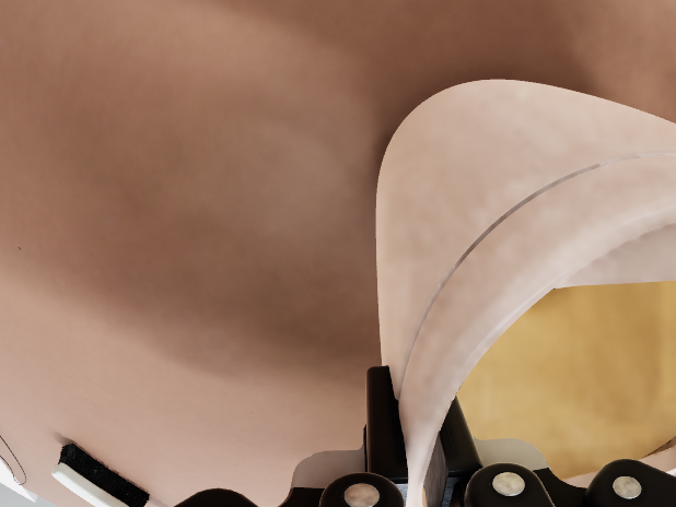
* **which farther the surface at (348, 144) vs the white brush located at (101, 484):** white brush located at (101, 484)
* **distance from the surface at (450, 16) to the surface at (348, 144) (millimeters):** 81
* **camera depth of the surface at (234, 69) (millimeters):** 170
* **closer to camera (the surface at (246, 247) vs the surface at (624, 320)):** surface at (624, 320)
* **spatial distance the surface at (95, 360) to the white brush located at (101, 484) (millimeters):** 254
